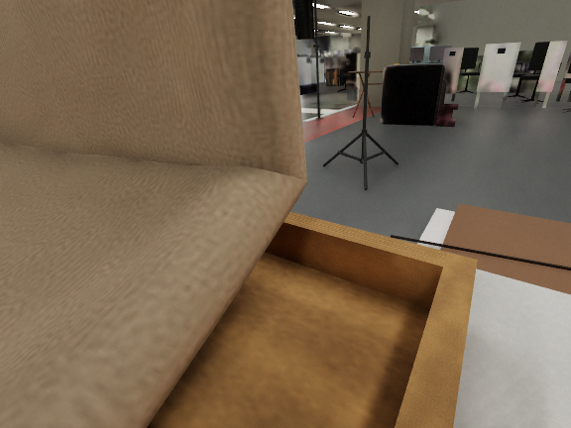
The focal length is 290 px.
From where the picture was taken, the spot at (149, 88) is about 87 millimeters away.
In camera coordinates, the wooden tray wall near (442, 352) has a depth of 53 millimeters.
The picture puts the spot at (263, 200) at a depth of 65 millimeters.
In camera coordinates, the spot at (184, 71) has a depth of 72 millimeters.
